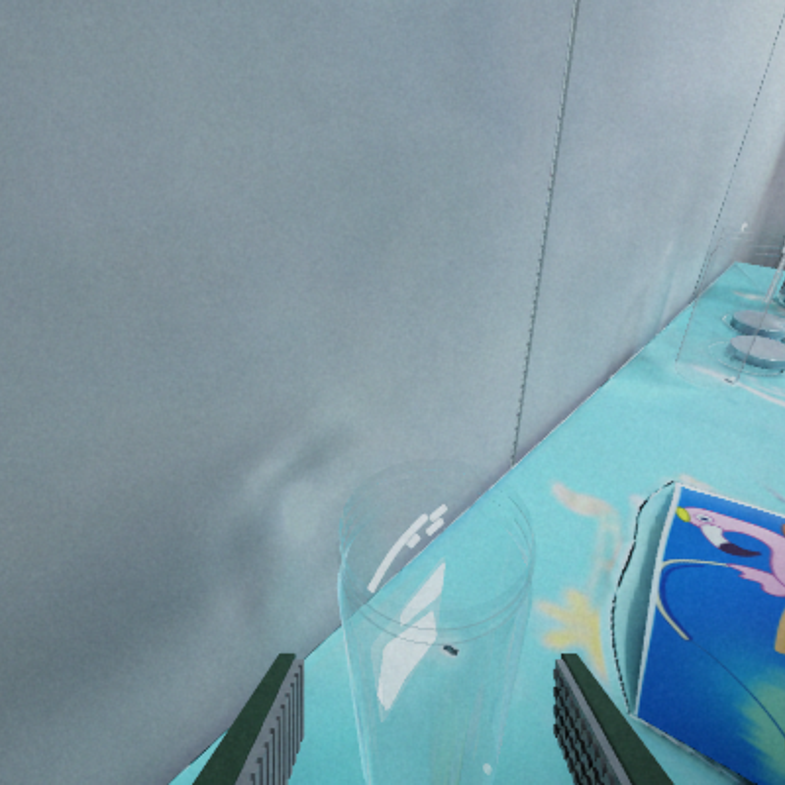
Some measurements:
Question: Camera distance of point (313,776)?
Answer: The camera is 165 millimeters from point (313,776).

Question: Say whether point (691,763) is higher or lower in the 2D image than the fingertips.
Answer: Point (691,763) is lower in the 2D image.

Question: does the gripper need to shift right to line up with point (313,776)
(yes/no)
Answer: No

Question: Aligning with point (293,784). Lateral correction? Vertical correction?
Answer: 46 millimeters left and 49 millimeters down to line up with point (293,784).

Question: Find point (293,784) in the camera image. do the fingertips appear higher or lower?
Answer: In the camera image, the fingertips appear higher than point (293,784).

